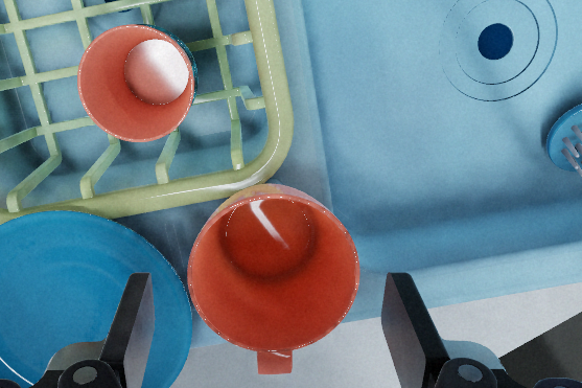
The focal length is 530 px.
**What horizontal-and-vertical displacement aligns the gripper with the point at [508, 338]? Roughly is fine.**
6 inches right, 5 inches down

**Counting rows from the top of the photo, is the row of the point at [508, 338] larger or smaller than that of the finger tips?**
larger

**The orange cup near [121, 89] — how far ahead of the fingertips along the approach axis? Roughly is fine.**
3 inches

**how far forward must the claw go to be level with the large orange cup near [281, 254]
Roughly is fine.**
2 inches

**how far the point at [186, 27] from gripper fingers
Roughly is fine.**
6 inches

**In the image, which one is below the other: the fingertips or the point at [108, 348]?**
the point at [108, 348]

